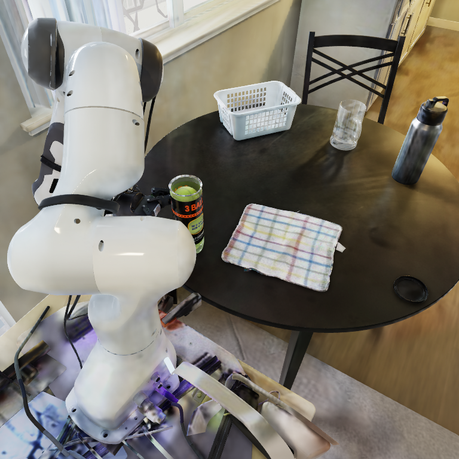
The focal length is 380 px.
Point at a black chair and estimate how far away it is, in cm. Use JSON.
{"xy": [314, 39], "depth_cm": 183.6}
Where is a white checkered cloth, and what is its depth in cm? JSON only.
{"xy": [262, 247], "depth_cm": 104.2}
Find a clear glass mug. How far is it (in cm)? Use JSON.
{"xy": [342, 140], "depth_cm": 135.7}
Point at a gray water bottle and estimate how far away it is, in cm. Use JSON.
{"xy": [422, 134], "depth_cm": 111.6}
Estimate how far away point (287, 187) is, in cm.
122.6
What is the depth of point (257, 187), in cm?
122.5
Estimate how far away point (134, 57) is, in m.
0.611
